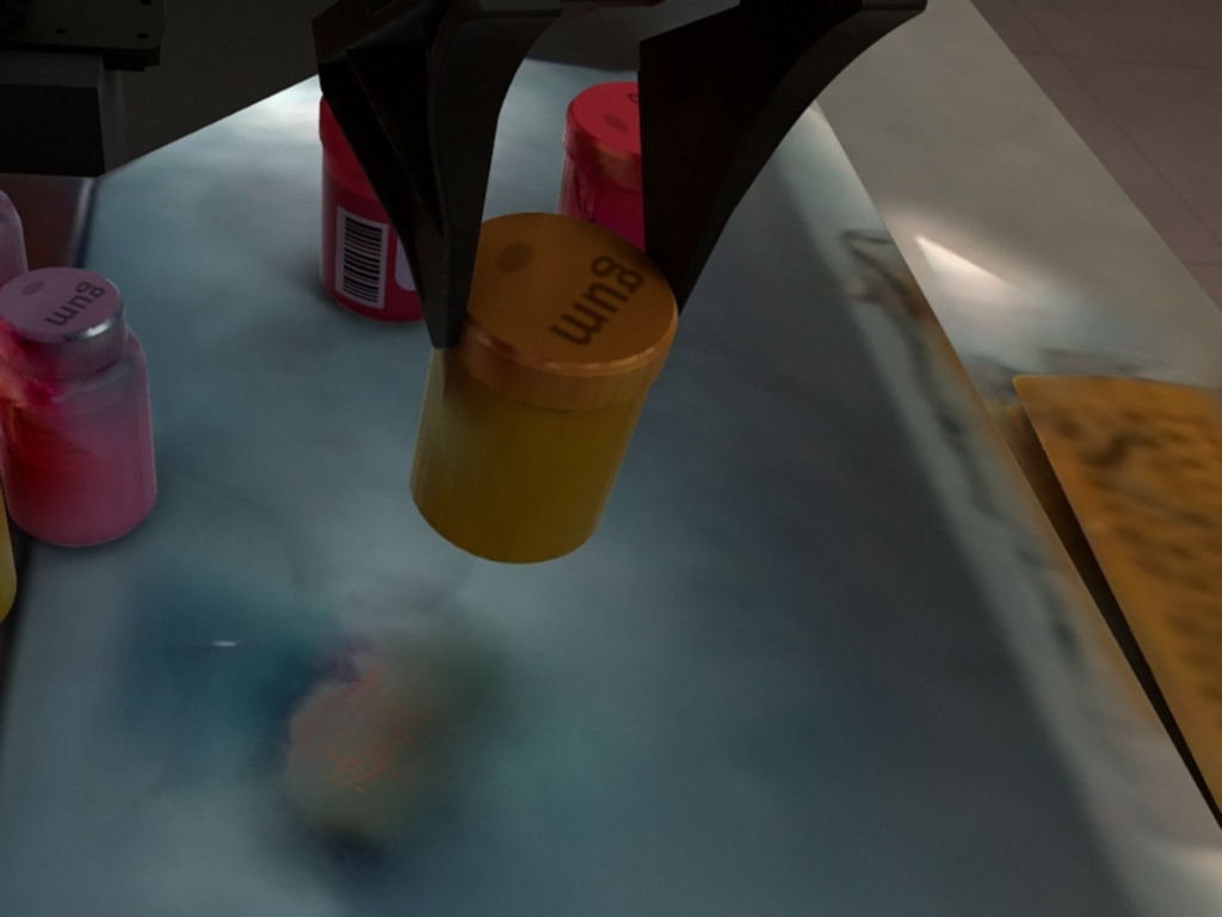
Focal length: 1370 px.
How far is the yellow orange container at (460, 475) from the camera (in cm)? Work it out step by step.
Real size ~ 5.9 cm
Edge pixels: (414, 444), (614, 481)
Size in the image = sqrt((614 - 414)**2 + (481 - 444)**2) = 203 px
Depth = focal length * real size / size in the image = 1370 * 5.9 / 203 = 39.8 cm
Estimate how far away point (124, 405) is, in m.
0.426
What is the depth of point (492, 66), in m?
0.284
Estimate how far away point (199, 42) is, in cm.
194.5
